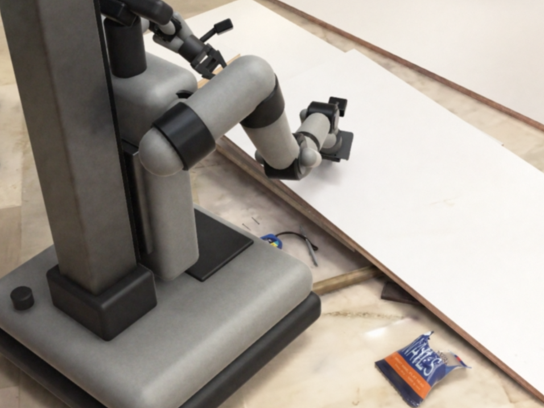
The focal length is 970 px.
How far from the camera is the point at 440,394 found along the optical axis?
185.7 cm

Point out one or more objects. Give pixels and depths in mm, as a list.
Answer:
- blue nail packet (427, 370): 1844 mm
- white board (429, 33): 2927 mm
- wooden handle (338, 281): 2079 mm

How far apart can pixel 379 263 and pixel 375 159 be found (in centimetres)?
33.4

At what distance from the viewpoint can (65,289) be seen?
1721 millimetres

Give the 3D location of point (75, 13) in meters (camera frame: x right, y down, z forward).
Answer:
(-0.284, -0.275, 1.399)

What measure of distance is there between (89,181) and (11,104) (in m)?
1.279

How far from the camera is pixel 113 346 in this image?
5.614ft

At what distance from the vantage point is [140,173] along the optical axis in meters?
1.633

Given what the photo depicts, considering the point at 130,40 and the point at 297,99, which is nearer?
the point at 130,40

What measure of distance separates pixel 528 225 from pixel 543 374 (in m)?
0.411

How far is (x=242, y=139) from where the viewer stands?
2336mm

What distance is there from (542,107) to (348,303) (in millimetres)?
903

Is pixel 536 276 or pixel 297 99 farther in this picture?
pixel 297 99

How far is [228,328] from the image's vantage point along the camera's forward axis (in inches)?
68.59

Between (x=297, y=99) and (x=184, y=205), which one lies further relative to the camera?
(x=297, y=99)

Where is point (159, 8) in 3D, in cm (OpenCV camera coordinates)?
(-17.2, -29.8, 147.2)

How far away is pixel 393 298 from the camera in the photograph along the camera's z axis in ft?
6.734

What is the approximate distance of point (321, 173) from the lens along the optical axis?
2253mm
